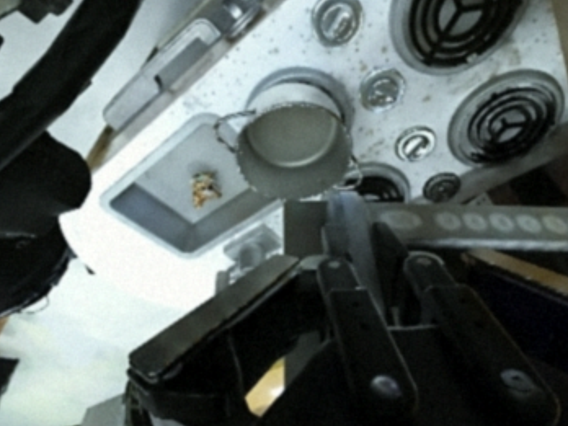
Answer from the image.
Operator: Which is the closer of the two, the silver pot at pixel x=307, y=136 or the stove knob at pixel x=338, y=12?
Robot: stove knob
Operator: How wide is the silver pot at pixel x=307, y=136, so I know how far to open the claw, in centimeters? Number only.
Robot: 13.5
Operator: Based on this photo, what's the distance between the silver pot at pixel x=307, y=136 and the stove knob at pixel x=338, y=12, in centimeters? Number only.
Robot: 13.7
